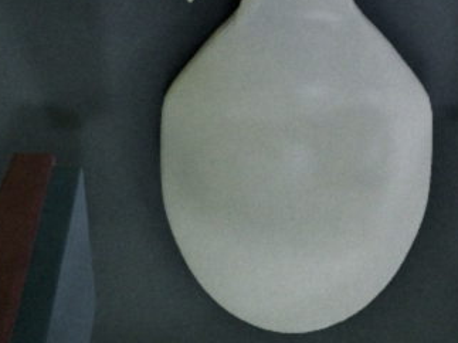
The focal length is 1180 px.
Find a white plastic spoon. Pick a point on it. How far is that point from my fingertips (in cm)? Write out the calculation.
Where the fingertips would meet: pixel (282, 232), depth: about 12.7 cm
White plastic spoon: pixel (261, 204), depth: about 13.9 cm
Forward = object depth - fingertip depth = 13.9 - 12.7 = 1.2 cm
Right of the fingertips: about -0.2 cm
Down from the fingertips: about -0.3 cm
Distance = sqrt(forward^2 + right^2 + down^2) = sqrt(1.2^2 + (-0.2)^2 + (-0.3)^2) = 1.3 cm
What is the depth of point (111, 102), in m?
0.15
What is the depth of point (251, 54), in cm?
13.3
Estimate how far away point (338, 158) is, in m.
0.14
